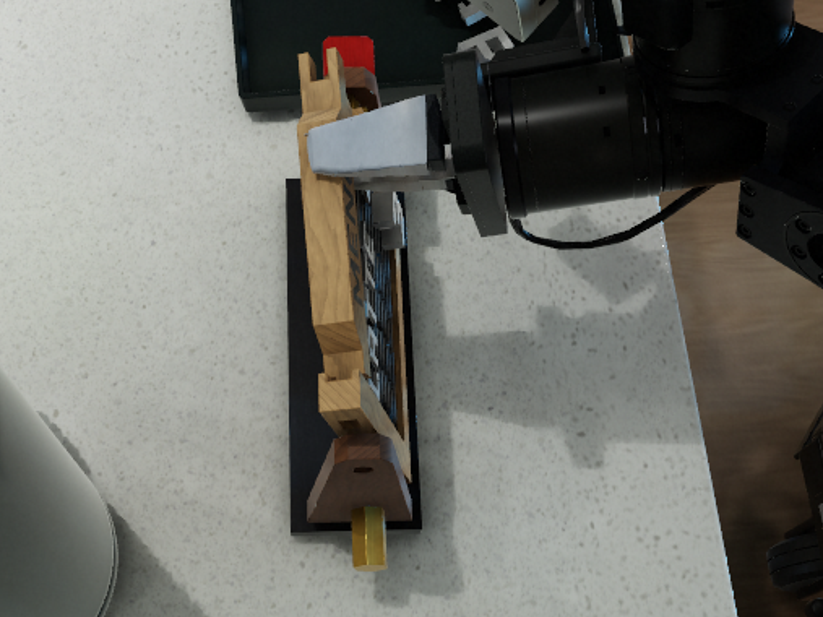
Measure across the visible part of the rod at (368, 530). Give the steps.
Actual size: about 3.2 cm
Edges: (367, 506), (370, 571)
Size in the image = sqrt((370 - 367)^2 + (571 - 506)^2) = 65 px
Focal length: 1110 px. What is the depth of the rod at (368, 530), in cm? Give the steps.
Depth = focal length * actual size / size in the image = 1110 * 3.2 / 65 = 54.6 cm
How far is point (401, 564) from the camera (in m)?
0.592
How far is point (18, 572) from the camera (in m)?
0.436
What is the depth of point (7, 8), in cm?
70.5
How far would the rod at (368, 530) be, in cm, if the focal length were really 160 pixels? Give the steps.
Depth = focal length * actual size / size in the image = 160 * 3.2 / 65 = 7.9 cm
